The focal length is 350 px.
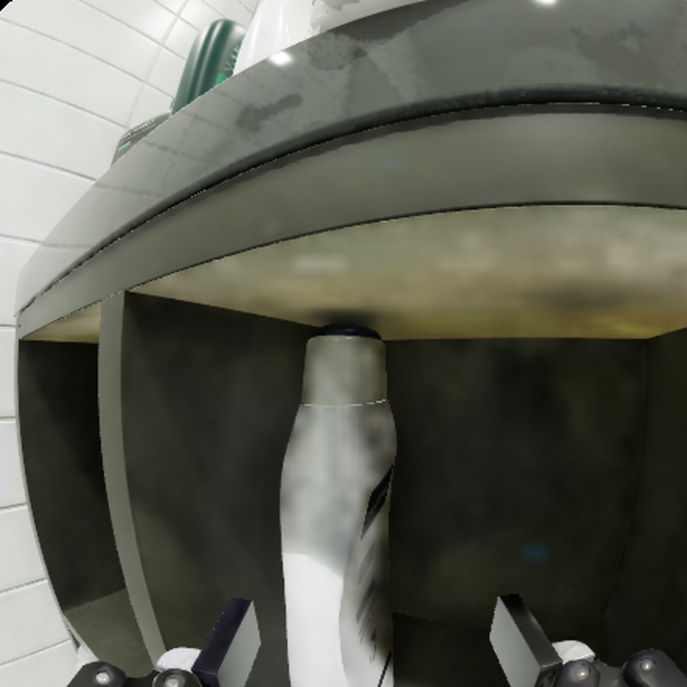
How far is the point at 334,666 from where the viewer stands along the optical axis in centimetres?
9.7

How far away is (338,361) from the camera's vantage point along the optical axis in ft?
0.42

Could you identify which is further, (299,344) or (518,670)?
(299,344)

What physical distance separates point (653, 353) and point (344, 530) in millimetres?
206

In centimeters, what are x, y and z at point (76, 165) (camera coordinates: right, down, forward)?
(-25.5, -17.7, 24.5)

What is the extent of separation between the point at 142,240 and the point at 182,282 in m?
0.02

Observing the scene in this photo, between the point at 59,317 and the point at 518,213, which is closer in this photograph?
the point at 518,213

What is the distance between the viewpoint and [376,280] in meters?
0.09

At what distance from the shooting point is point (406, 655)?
0.18 metres

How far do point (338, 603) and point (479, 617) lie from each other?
19.0 centimetres

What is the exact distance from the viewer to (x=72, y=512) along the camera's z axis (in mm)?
210

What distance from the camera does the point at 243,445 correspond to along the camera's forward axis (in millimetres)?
135

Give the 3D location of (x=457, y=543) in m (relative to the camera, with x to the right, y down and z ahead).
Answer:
(0.083, 0.145, 0.220)

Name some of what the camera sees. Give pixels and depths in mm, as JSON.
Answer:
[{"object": "white bottle", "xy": [352, 442], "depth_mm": 121}]

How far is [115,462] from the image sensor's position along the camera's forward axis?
0.09 m

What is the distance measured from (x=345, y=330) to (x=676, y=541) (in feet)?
0.62

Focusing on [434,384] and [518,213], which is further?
[434,384]

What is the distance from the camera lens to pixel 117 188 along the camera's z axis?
0.10 metres
